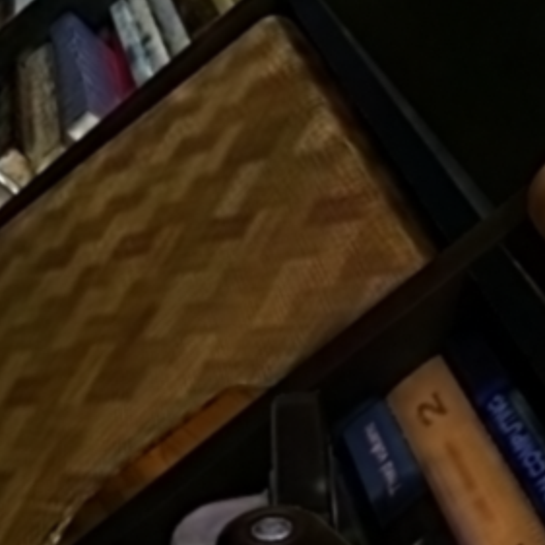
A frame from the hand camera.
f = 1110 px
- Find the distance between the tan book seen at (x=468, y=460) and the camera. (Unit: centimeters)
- 40.0 cm.
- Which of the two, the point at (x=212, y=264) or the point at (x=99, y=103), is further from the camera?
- The point at (x=99, y=103).
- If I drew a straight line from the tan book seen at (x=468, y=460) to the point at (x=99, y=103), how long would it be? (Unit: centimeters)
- 57.4 cm.
